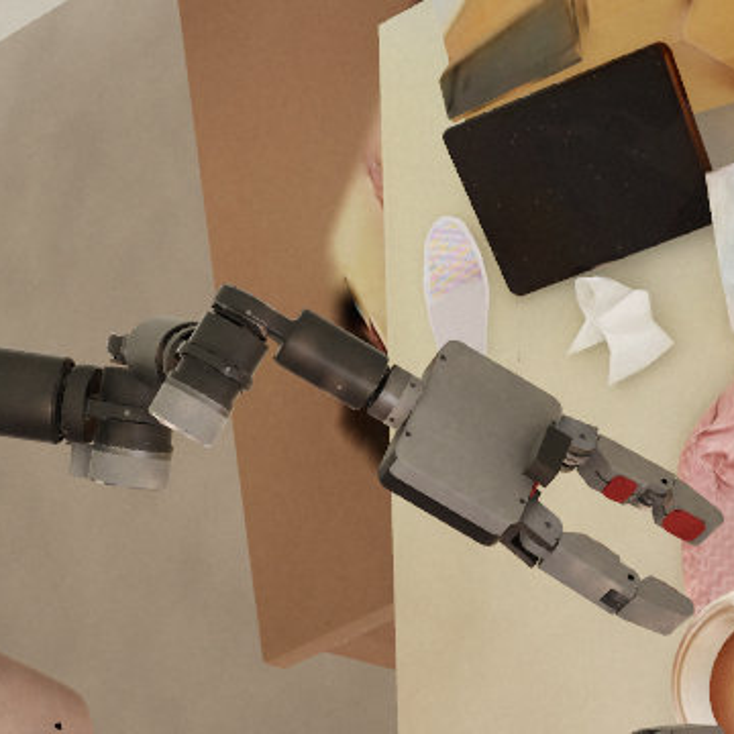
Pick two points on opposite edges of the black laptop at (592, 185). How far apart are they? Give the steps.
Real size ≈ 17.7 cm
Opposite edges: (552, 83), (622, 258)
Apparent size = √((622 - 552)² + (258 - 83)²) = 188 px
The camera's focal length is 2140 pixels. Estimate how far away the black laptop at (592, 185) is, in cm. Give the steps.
Depth = focal length · real size / apparent size = 2140 · 17.7 / 188 = 201.5 cm
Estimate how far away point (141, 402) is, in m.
1.913
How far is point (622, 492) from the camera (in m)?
1.760
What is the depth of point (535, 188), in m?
2.036
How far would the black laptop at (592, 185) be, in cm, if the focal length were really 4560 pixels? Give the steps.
Depth = focal length · real size / apparent size = 4560 · 17.7 / 188 = 429.3 cm
